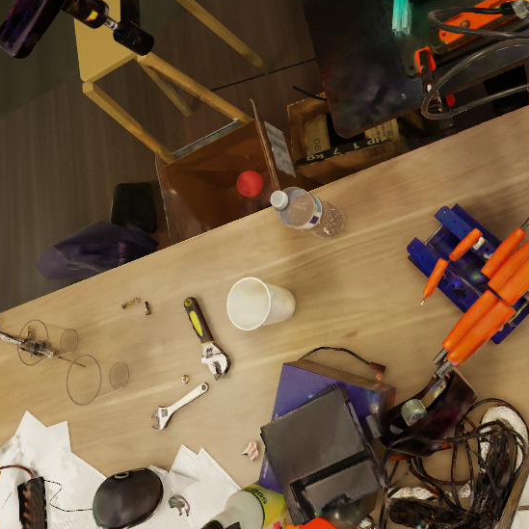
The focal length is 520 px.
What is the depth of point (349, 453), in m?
0.752
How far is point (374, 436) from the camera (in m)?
0.761
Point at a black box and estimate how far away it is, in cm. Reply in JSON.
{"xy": [338, 456], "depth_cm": 75.8}
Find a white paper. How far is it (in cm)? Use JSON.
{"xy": [71, 474], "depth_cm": 110.8}
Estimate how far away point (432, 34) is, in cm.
81.3
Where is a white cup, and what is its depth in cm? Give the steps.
Pixel: (258, 307)
Endpoints: (227, 309), (290, 292)
Size in the image = sqrt((290 - 227)**2 + (309 - 292)**2) = 65 px
True size ~ 12.2 cm
Depth = focal length * true size / size in the image = 520 * 12.2 / 65 = 97.6 cm
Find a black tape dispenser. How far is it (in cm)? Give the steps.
Pixel: (450, 407)
Endpoints: (393, 449), (464, 378)
Size in the image = sqrt((464 - 393)**2 + (449 - 378)**2) = 100 px
True size ~ 14.7 cm
Depth = focal length * true size / size in the image = 520 * 14.7 / 100 = 76.4 cm
